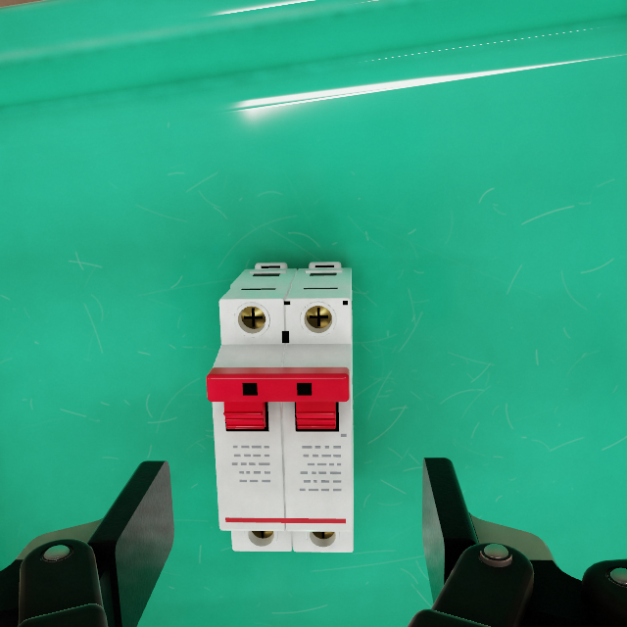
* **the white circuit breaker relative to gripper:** 0.4 inches left, 0.4 inches up and 0.6 inches forward
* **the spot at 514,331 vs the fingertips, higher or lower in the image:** higher
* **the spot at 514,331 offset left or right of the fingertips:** 2.7 inches right
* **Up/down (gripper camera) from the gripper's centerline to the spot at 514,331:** up
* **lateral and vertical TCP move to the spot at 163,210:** 2.0 inches left and 2.3 inches up
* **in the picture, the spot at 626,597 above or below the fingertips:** below
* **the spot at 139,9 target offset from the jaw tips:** 1.8 inches left, 4.5 inches up and 1.8 inches forward
